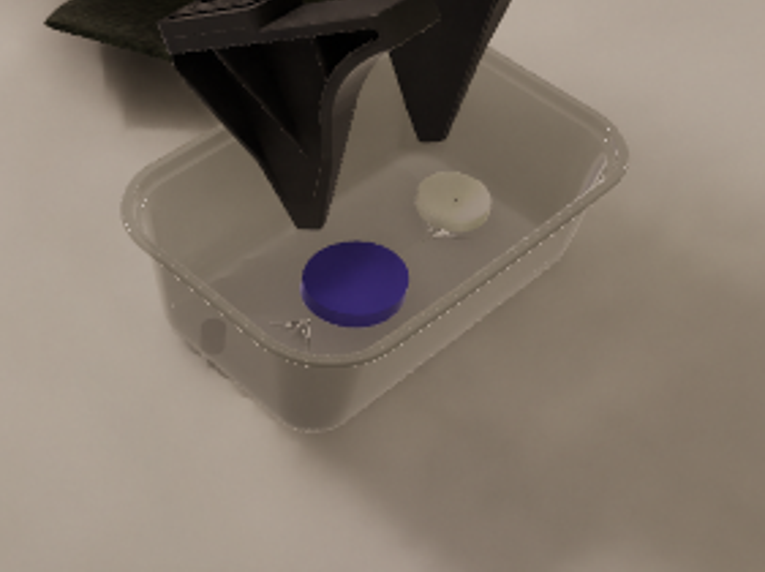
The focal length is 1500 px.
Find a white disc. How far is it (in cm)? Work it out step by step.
Pixel: (458, 194)
Edge pixels: (416, 201), (490, 201)
Size in the image = 490 - 416 = 74 px
Physical size ≈ 2.9 cm
Depth = focal length · physical size / size in the image = 1500 · 2.9 / 74 = 58.8 cm
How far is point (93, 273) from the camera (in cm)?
54.6
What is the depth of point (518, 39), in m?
0.685
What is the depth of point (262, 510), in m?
0.472
